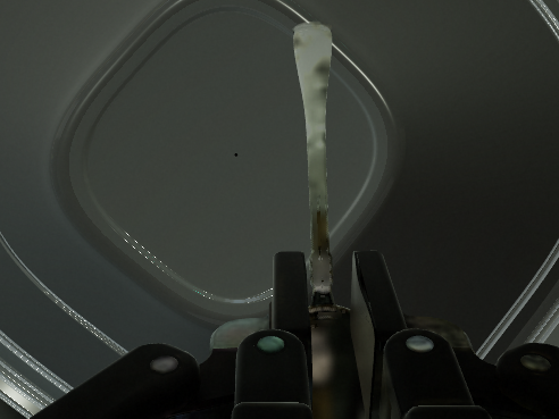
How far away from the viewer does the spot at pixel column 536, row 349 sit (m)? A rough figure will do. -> 0.13 m
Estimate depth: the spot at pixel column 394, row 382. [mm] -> 121 mm
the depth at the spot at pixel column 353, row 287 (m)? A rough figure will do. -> 0.17 m
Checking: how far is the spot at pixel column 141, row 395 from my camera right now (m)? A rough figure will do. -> 0.12 m
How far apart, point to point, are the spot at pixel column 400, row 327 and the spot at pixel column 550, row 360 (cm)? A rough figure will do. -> 3 cm
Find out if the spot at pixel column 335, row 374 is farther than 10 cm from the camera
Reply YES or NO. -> YES
